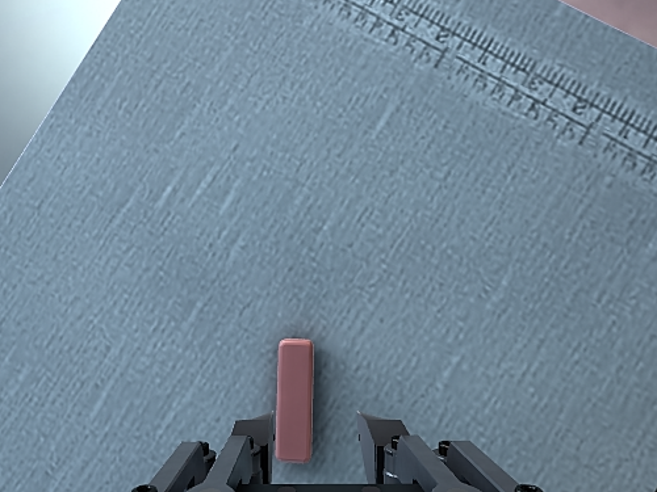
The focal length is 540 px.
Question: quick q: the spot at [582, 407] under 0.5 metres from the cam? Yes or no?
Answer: yes

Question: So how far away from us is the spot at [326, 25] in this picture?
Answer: 0.285 metres

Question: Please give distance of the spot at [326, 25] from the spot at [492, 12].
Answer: 0.085 metres

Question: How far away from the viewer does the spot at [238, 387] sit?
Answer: 0.270 metres

